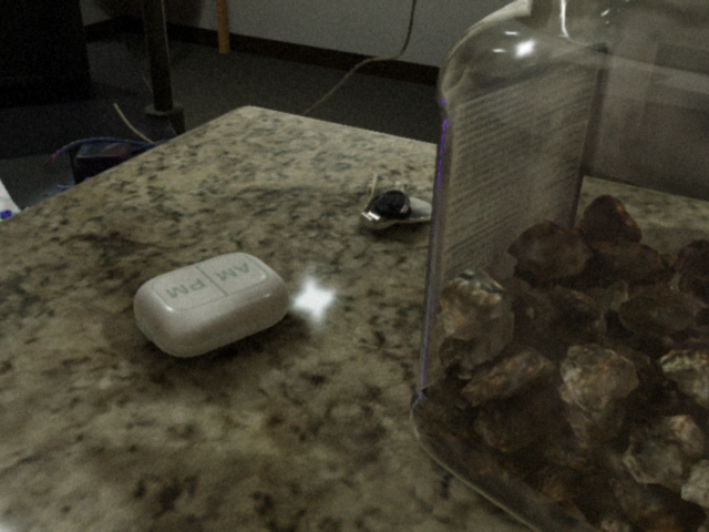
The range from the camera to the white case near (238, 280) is 11.8 inches.
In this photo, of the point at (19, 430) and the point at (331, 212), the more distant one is the point at (331, 212).
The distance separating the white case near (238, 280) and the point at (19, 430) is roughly 3.8 inches.
